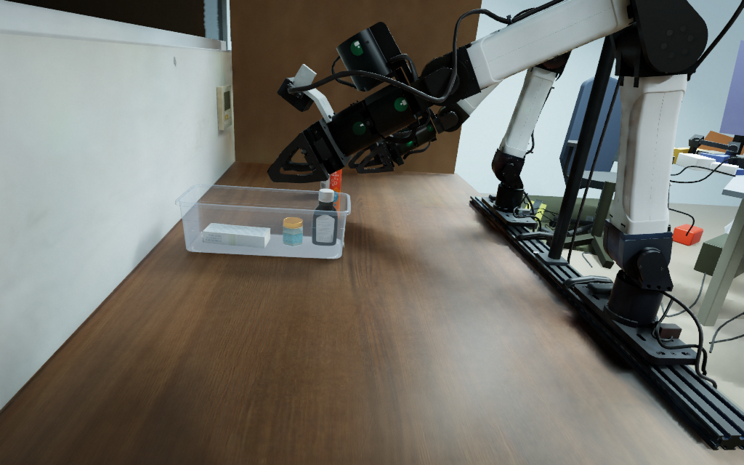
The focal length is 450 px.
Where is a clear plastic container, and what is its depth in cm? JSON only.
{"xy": [288, 212], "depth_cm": 81.1}
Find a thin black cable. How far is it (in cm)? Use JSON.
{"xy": [599, 143], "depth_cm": 79.2}
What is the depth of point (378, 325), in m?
0.663
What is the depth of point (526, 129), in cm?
103.1
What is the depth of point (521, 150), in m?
1.040
